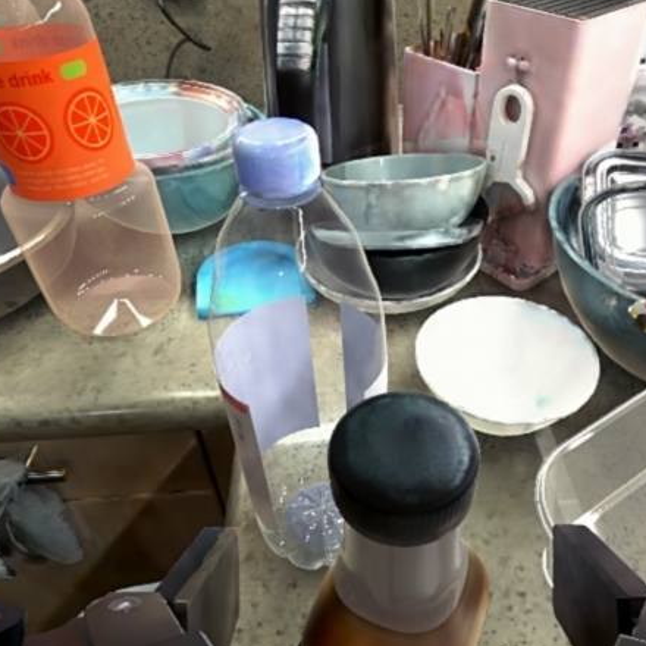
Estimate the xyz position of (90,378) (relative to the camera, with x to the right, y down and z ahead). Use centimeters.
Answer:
(-18.8, 4.6, 49.5)

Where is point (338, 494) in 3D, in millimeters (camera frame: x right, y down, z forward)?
(4, 44, 147)

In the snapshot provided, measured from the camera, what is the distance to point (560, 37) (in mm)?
428

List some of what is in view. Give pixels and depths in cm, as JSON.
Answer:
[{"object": "large clear bottle", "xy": [102, 225], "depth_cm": 46.0}, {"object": "white bowl", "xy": [496, 353], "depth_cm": 45.0}]

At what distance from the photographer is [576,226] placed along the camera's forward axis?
0.504m

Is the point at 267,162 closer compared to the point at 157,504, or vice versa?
the point at 267,162

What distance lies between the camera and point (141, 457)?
56.3 centimetres

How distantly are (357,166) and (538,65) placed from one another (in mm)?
192

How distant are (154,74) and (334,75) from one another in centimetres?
44.0

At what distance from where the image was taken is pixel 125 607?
9.1cm

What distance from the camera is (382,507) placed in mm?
137

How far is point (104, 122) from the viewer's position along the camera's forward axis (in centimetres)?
44.3

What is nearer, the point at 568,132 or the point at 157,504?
the point at 568,132

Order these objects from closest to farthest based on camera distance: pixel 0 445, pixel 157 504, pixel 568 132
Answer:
pixel 568 132 → pixel 0 445 → pixel 157 504

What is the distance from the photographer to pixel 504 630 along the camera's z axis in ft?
1.020

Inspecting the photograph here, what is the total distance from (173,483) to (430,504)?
500mm

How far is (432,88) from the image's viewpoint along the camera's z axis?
557 millimetres

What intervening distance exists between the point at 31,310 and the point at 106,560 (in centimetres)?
30.4
